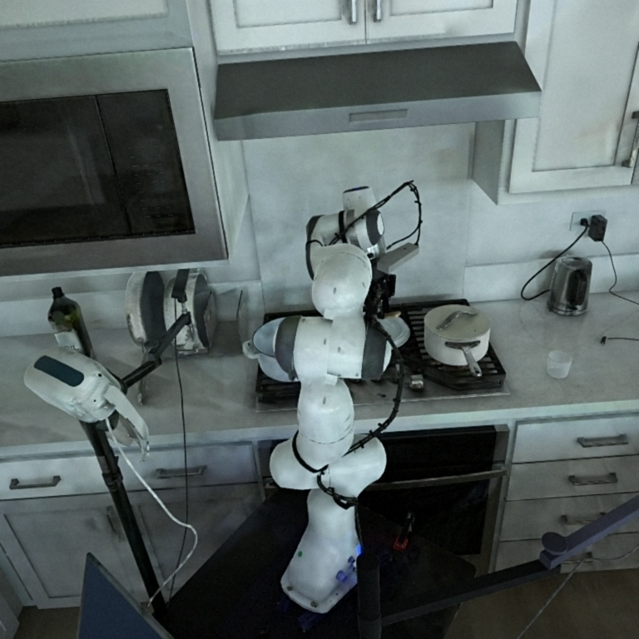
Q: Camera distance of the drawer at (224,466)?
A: Roughly 1.68 m
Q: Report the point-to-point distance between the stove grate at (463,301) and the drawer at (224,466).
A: Roughly 1.04 m
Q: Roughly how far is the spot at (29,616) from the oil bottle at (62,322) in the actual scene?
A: Roughly 1.22 m
